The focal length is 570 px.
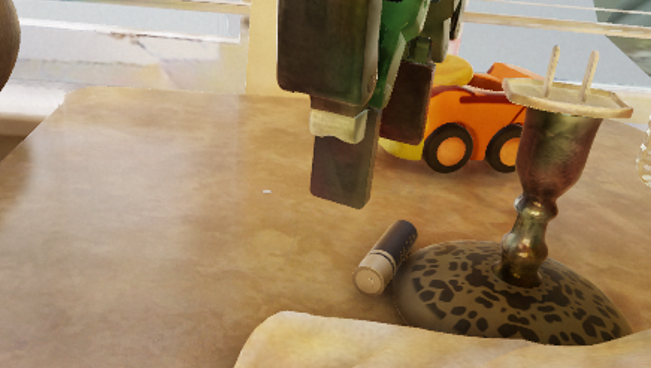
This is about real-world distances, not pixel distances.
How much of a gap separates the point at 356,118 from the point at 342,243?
0.357 feet

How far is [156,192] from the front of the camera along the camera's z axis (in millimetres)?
304

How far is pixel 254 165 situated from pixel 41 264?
0.15m

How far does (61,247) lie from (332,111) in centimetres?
14.3

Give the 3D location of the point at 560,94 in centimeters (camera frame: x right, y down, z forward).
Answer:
(8.5, -3.2, 20.8)

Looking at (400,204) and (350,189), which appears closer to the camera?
(350,189)

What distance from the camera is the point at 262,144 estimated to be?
1.265ft

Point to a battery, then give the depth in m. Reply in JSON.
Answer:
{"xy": [393, 247], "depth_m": 0.249}

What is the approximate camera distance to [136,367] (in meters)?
0.19

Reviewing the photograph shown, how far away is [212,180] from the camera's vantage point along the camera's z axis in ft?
1.07

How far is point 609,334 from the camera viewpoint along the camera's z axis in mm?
216

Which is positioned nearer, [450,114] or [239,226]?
[239,226]

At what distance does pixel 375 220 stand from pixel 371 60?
0.15 metres

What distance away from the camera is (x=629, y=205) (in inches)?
13.98

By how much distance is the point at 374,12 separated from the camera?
151 mm

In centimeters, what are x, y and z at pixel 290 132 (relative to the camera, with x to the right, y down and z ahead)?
(-2.6, -3.8, 41.4)

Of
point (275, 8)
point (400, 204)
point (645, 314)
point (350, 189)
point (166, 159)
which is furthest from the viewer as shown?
point (275, 8)

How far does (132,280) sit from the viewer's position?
23.0cm

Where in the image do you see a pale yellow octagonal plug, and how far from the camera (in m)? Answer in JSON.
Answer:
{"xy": [578, 96], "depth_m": 0.206}
